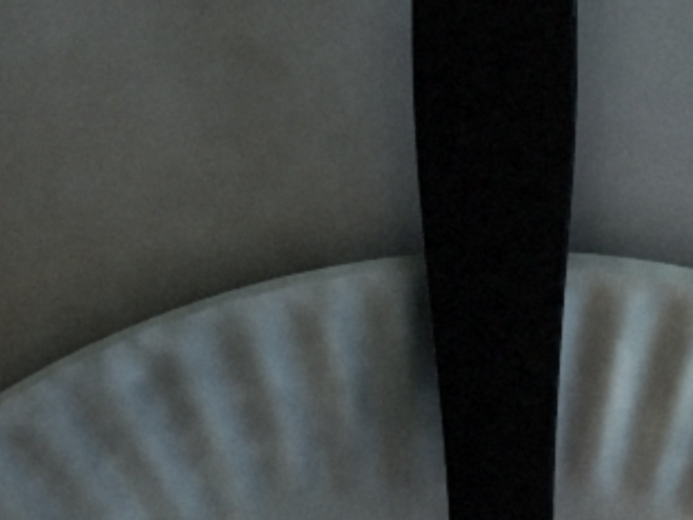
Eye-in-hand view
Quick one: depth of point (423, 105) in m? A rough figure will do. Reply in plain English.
The distance between the lens and point (423, 105) is 0.17 m.
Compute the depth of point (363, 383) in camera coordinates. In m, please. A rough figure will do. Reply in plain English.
From the viewpoint of this photo, point (363, 383) is 0.18 m away.
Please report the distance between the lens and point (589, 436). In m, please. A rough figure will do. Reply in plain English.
The distance from the camera to point (589, 436) is 0.18 m.
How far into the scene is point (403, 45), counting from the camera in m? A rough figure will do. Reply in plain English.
The depth of point (403, 45) is 0.20 m.
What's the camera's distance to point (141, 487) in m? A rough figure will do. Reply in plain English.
Point (141, 487) sits 0.18 m from the camera.
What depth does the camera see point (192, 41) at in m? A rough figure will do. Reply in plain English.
Seen from the camera, point (192, 41) lies at a depth of 0.20 m.
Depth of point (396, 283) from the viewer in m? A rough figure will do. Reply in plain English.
Point (396, 283) is at a depth of 0.17 m.
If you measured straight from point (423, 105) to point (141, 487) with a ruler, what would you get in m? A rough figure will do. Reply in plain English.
Taking depth into account, point (423, 105) and point (141, 487) are 0.06 m apart.
